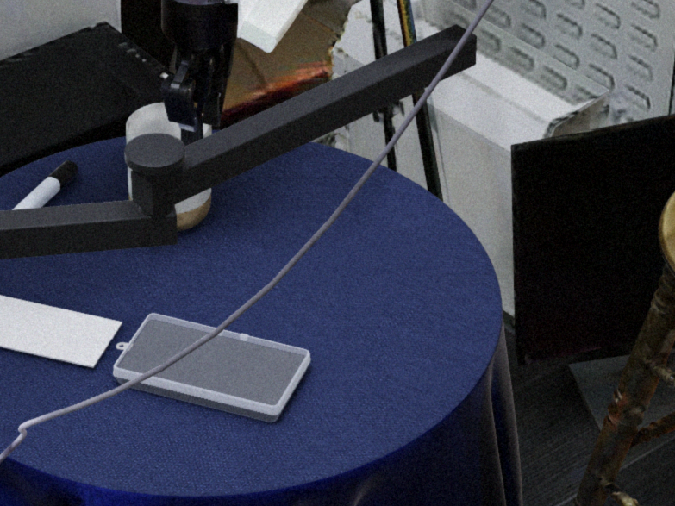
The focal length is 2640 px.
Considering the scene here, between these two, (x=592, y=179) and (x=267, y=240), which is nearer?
(x=267, y=240)

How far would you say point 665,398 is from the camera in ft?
12.049

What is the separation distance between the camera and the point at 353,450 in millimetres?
2464

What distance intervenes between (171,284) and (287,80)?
1.511 m

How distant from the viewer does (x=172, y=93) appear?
2545 mm

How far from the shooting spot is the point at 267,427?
248.9 centimetres

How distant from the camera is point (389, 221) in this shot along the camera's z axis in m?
2.762

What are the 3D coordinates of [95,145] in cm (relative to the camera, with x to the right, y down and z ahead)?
(-26.3, -11.7, 286.8)

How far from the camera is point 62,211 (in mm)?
1617

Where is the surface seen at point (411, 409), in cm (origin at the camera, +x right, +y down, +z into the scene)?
(7.1, 14.9, 251.4)

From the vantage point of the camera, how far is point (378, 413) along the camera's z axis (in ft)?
8.230

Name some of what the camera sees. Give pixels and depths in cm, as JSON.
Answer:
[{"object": "white rectangular slab", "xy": [51, 323], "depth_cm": 260.2}, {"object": "white marker", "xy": [29, 202], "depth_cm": 274.9}]

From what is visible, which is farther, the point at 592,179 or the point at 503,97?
the point at 503,97

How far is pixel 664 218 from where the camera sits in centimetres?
302.2

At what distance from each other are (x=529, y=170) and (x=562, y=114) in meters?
0.283

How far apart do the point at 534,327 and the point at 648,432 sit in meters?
0.252

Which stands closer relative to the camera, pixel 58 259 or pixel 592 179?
pixel 58 259

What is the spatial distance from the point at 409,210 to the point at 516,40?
102.0 cm
